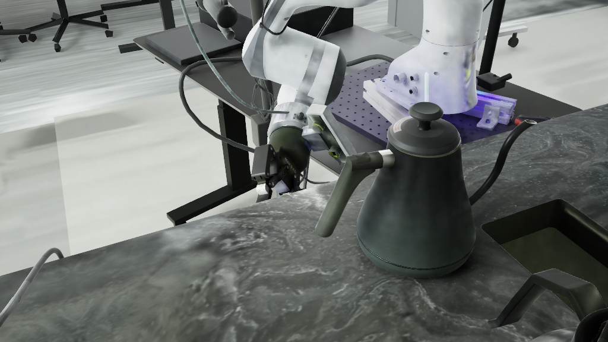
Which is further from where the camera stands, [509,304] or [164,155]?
[164,155]

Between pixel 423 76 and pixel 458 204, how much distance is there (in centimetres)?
52.2

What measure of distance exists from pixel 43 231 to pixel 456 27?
5.755ft

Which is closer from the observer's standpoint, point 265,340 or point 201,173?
point 265,340

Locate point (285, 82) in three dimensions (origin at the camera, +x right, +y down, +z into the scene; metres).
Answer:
(-0.031, -0.152, 0.940)

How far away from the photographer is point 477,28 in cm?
104.6

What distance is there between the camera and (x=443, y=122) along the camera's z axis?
63.4cm

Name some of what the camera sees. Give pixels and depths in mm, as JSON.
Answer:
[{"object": "black kettle", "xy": [430, 217], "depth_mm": 623}]

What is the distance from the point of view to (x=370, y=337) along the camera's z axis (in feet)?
1.93

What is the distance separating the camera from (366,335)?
1.940 feet

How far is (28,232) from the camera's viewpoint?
2.10 meters

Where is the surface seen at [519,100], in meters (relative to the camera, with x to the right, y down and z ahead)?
(0.514, -0.168, 1.304)

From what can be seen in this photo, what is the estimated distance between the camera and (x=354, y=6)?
2.538ft

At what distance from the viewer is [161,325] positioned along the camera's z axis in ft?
2.01

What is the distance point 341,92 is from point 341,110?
0.09 meters

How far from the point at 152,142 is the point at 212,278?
208.0 cm

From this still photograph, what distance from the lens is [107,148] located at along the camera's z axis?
2.60 meters

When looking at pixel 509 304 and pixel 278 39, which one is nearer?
pixel 509 304
